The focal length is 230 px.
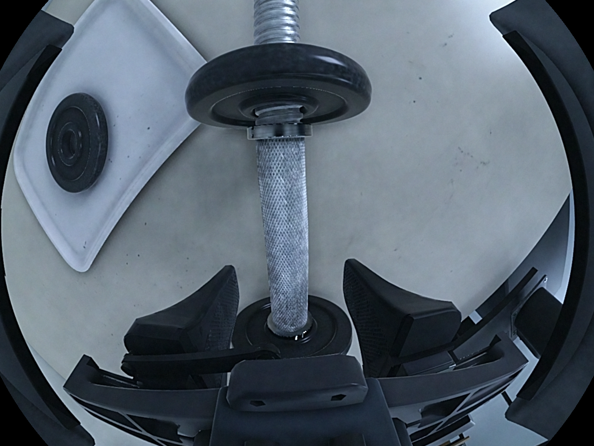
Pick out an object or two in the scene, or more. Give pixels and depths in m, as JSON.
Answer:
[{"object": "black plate", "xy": [247, 85], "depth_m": 0.068}, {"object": "silver dumbbell bar", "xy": [288, 156], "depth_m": 0.105}]

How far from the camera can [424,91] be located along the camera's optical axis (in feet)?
0.478

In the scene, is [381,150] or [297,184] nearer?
[297,184]

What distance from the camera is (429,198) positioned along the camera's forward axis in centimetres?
17.9

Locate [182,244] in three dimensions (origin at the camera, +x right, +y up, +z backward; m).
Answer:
(-0.100, -0.019, -0.183)

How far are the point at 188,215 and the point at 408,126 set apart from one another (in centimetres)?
19.1

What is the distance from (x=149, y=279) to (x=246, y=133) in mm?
170

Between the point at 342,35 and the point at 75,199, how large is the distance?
0.283 m

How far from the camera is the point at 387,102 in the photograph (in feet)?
0.491

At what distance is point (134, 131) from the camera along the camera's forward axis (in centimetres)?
14.1

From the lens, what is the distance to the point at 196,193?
0.168 meters

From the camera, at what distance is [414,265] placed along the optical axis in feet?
0.668

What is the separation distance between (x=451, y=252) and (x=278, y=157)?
8.08 inches

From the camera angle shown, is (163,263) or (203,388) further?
(163,263)

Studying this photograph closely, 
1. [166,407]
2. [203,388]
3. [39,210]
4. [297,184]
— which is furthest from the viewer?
[39,210]

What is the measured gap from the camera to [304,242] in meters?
0.127

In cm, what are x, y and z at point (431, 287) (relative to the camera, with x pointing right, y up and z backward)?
(14.9, -7.1, -21.7)

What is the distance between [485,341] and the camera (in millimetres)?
233
